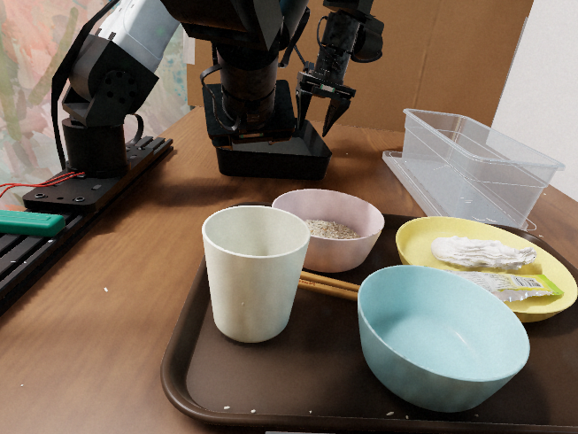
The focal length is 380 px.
Check whether the width of the blue bowl located at (406, 344) is under 0.28 m. Write 1 for yes and 0 for no.
1
What is the direct line distance between the blue bowl located at (406, 344) and the clear plastic bin located at (450, 158)? Give it in m. Use a full sentence.
distance from the blue bowl located at (406, 344) to the clear plastic bin located at (450, 158) is roughly 0.32 m
I'd like the distance from the camera to the pale pink bowl located at (333, 205). Give it in m. Use a full sentence.
The pale pink bowl located at (333, 205) lies at roughly 0.45 m from the camera.
